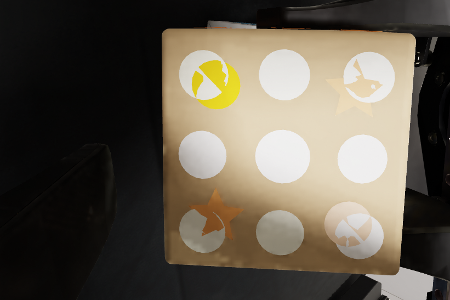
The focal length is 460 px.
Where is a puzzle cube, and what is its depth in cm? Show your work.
Pixel: (258, 124)
Opposite edges: (162, 141), (407, 154)
Span in pixels = √((407 − 162)² + (154 − 141)²) = 245 px
Actual span ≈ 5.5 cm
Distance = focal length × actual span / span in pixels = 460 × 5.5 / 245 = 10.3 cm
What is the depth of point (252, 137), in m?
0.10
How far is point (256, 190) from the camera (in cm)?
10.4
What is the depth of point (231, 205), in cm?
10.5
